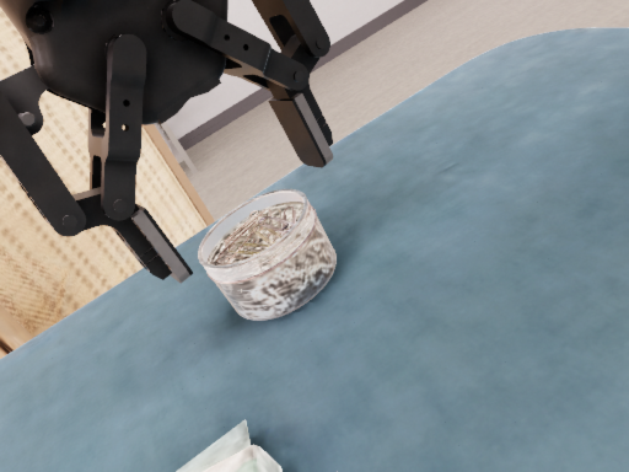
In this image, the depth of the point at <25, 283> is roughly 58.2 centimeters.
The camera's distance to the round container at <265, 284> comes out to 24.7 centimeters.
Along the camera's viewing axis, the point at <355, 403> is 19.8 centimeters out.
